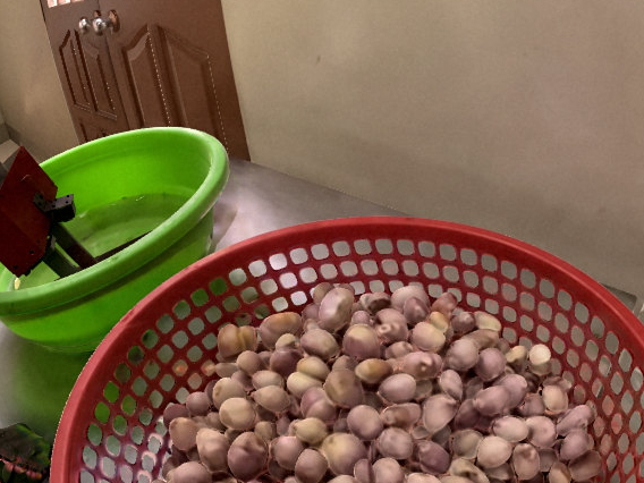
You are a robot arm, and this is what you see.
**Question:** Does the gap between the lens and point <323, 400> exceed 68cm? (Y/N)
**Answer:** N

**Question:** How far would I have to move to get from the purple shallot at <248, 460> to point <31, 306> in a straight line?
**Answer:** 26.9cm

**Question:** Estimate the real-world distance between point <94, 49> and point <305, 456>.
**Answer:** 149.1cm

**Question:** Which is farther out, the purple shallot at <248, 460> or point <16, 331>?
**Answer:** point <16, 331>

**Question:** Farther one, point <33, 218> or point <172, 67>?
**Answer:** point <172, 67>

